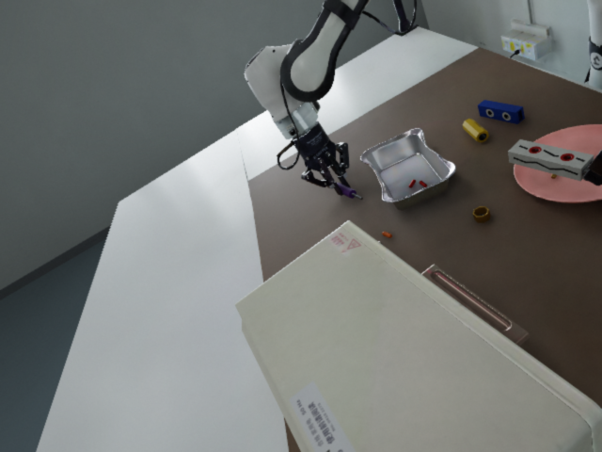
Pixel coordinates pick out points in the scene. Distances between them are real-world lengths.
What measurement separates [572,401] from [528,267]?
0.359 meters

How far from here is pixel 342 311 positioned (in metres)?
0.462

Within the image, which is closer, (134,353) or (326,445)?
(326,445)

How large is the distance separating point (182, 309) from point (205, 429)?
1.102 feet

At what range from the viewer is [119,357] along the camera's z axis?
948 mm

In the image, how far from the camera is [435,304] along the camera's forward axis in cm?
41.6

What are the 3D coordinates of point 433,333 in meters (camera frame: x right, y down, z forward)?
(0.129, 0.105, 0.393)

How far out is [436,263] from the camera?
2.327 ft

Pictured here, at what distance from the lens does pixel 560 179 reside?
0.704 metres

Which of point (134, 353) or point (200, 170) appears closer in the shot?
point (134, 353)

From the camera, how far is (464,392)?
341 mm

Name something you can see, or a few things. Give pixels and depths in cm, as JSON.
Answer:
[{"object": "silver foil tray", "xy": [397, 160], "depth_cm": 96.5}, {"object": "yellow octagonal tube", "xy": [480, 133], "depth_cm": 86.2}, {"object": "blue handle", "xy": [518, 116], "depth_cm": 85.5}]

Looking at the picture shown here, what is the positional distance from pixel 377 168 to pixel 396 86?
1.408ft

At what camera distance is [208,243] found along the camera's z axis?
112.5cm

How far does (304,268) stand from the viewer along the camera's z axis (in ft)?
1.785

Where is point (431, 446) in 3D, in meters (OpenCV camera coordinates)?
(0.104, 0.177, 0.322)

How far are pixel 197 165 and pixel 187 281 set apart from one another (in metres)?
0.678

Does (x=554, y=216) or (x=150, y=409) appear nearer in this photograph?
(x=554, y=216)
